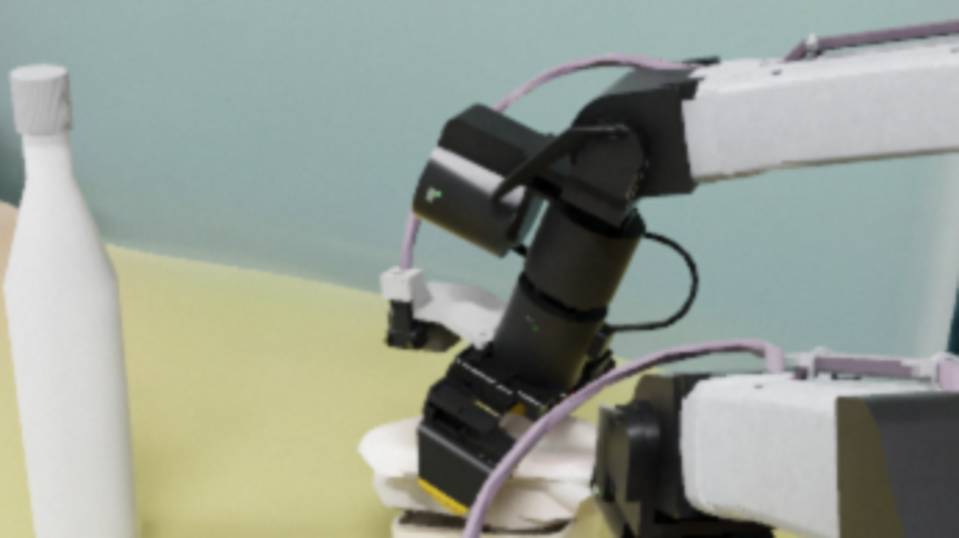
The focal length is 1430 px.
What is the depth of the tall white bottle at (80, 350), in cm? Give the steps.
Physical size: about 6.9 cm
Endpoints: (14, 357), (124, 347)
Size in pixels = sqrt((124 - 14)^2 + (357 - 347)^2) = 110 px
Depth = focal length * physical size / size in pixels = 1430 * 6.9 / 110 = 89.7 cm
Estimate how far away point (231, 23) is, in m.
1.855
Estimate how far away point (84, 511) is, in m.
0.953
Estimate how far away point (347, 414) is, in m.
1.190
